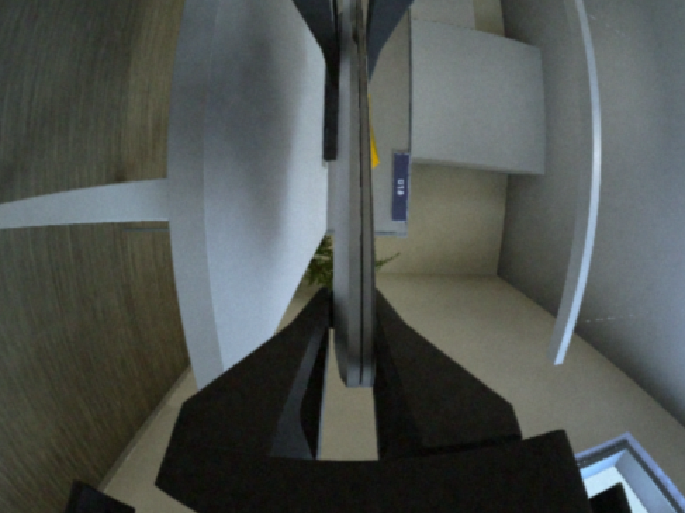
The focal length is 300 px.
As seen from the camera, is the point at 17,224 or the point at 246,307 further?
the point at 17,224

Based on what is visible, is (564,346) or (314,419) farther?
(564,346)

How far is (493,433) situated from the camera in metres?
0.038

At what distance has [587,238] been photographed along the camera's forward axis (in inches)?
38.79

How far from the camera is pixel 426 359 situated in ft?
0.199

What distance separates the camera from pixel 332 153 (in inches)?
31.44

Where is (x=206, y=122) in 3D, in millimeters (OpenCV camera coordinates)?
(-71, -69, 134)

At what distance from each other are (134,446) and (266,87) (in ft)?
4.740

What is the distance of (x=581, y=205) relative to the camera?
1.009 metres

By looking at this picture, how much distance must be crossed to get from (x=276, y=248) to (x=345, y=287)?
0.764 ft

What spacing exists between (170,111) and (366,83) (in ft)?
0.349

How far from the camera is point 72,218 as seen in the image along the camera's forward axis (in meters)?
0.309

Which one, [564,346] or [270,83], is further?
[564,346]

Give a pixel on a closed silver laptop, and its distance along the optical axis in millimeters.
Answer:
[359,335], 79 millimeters

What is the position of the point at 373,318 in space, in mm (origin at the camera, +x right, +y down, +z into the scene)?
(8, 17, 81)

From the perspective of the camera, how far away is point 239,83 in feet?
0.556

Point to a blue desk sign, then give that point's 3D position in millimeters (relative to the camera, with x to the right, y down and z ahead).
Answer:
[401,193], at (189, -203, 936)

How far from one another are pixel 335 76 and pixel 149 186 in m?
0.265

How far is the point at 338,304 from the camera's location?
0.290 ft
